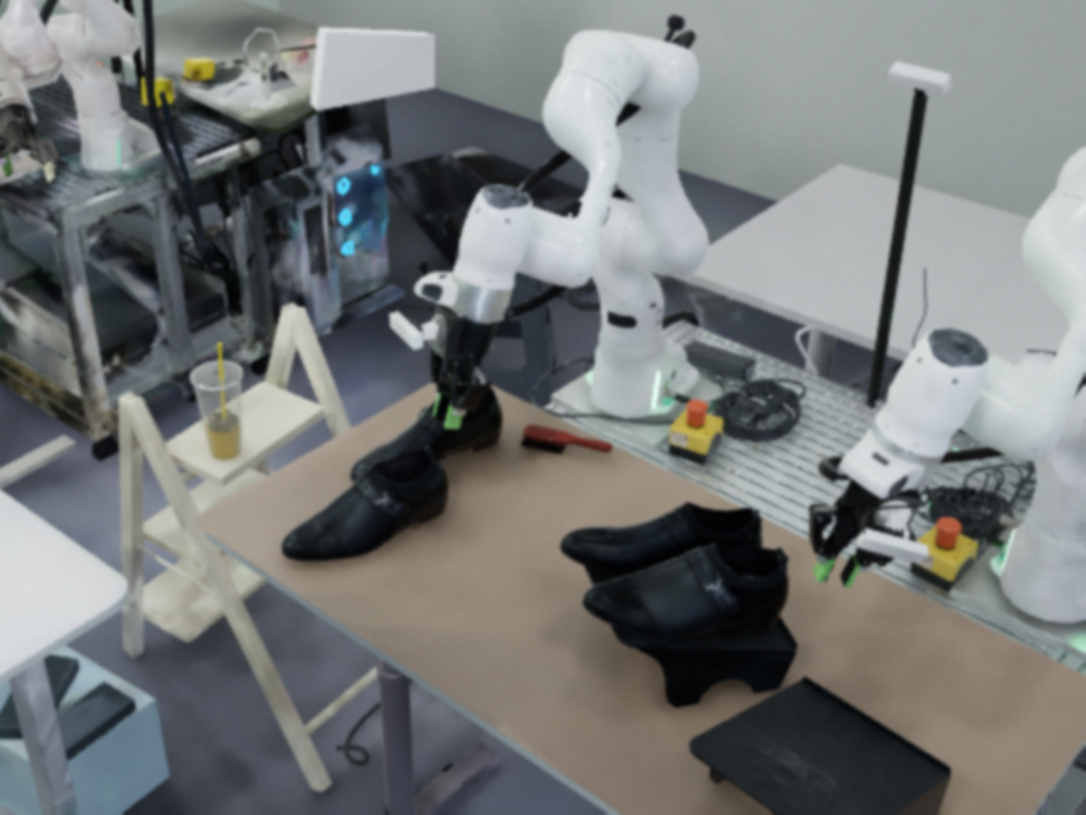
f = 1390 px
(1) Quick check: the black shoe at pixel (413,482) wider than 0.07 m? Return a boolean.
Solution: true
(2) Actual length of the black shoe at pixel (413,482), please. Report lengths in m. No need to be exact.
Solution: Along its longest axis, the black shoe at pixel (413,482) measures 0.3 m.
